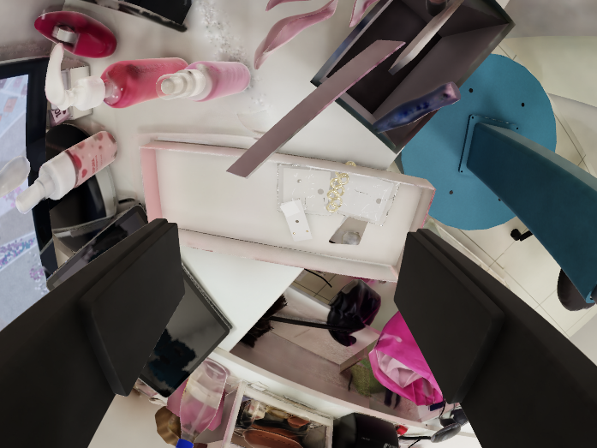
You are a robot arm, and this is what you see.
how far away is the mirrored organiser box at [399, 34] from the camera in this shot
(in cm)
Estimated at 19.0 cm.

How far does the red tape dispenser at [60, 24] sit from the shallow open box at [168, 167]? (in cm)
It's about 24.6 cm.

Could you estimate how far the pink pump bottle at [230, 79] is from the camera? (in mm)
It's about 213 mm away.

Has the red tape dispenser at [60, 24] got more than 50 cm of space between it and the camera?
nope

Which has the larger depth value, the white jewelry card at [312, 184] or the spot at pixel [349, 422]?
The spot at pixel [349, 422], it's more distant.

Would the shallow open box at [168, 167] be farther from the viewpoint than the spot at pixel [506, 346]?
yep

